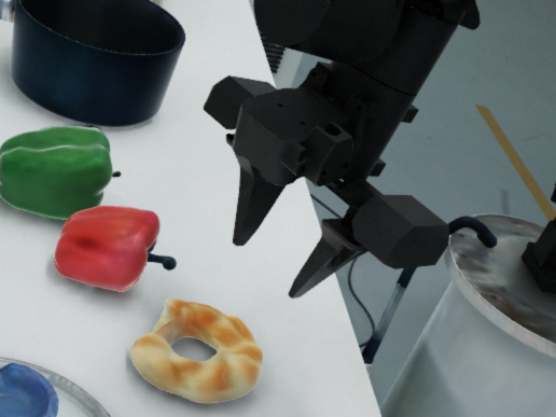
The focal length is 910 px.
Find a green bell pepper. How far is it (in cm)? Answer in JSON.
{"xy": [67, 171], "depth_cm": 71.9}
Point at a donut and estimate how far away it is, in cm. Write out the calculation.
Location: (210, 324)
Endpoints: (149, 332), (259, 377)
Apparent span = √((259 - 149)² + (377 - 332)²) = 119 px
Real span ≈ 8.6 cm
Depth = focal length · real span / apparent span = 910 · 8.6 / 119 = 65.8 cm
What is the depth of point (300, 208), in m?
0.904
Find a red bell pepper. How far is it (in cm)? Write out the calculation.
Location: (123, 248)
Endpoints: (60, 237), (175, 258)
Apparent span = √((175 - 60)² + (258 - 237)²) = 117 px
Real span ≈ 8.8 cm
Depth = focal length · real span / apparent span = 910 · 8.8 / 117 = 68.4 cm
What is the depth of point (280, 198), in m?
0.907
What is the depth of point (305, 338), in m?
0.744
